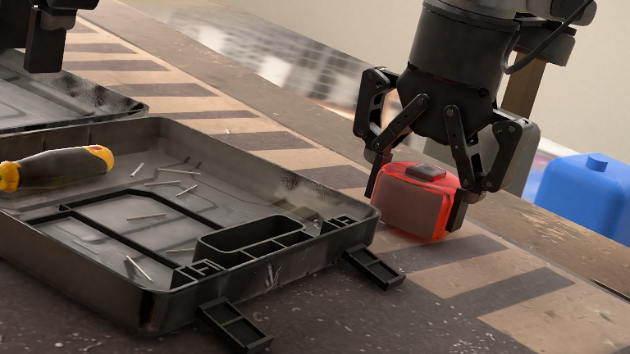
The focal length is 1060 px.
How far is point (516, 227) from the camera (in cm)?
96.3
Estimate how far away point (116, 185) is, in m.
0.788
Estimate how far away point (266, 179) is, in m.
0.843
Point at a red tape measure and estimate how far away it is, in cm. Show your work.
Position in the image: (421, 201)
Opposite edges: (374, 186), (451, 207)
Size in pixels = sqrt((451 - 374)^2 + (207 - 186)^2) = 80 px
Physical size: about 6.5 cm
Depth = focal length * physical size / size in pixels = 1060 * 6.5 / 80 = 86.1 cm
